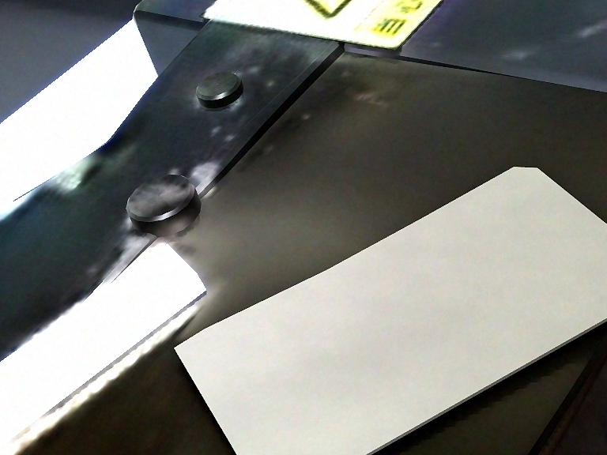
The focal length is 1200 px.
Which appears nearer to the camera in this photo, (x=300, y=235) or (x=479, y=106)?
(x=300, y=235)

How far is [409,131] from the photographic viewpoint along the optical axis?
1.198 ft

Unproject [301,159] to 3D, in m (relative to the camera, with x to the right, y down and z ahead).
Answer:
(-0.001, -0.021, 0.370)

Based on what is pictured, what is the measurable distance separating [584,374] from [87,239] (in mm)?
160

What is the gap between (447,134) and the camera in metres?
0.358

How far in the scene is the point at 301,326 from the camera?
30.7cm

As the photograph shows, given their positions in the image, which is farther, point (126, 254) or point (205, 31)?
point (205, 31)

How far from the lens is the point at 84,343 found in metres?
0.330

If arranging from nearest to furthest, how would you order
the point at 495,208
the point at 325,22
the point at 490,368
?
the point at 490,368 < the point at 495,208 < the point at 325,22

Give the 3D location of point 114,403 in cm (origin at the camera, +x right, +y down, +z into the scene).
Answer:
(-4.9, 4.6, 31.1)

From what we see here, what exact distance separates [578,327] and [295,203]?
0.103 metres

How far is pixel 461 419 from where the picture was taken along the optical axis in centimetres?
27.6

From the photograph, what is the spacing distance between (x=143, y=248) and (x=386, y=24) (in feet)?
0.394

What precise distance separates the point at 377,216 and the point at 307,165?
3.8cm

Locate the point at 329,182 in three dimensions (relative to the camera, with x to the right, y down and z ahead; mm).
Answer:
(8, -14, 357)

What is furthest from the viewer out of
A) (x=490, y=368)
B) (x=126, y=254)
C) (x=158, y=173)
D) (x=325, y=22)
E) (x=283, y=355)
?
(x=325, y=22)

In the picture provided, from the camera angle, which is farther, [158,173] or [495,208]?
[158,173]

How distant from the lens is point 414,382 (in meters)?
0.283

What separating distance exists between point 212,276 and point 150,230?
0.100 ft

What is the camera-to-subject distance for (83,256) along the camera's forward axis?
360mm

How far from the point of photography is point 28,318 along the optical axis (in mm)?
346

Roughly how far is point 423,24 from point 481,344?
0.153 meters

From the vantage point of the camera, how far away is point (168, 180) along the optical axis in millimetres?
367
